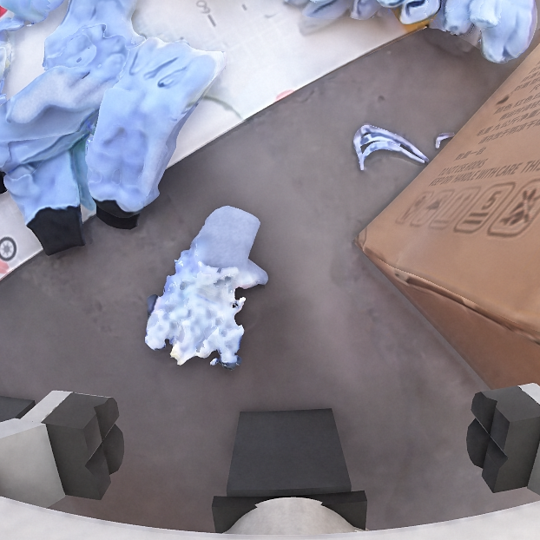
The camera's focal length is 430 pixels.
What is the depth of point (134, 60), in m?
0.508
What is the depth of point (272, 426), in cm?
57.0
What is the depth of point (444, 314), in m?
0.308
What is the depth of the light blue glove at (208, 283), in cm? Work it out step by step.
Physical span ≈ 22.0 cm
Edges: (183, 362), (233, 207)
Apparent span = √((233 − 183)² + (362 − 207)²) = 163 px
Depth = focal length × physical span ÷ apparent span = 430 × 22.0 ÷ 163 = 58.0 cm
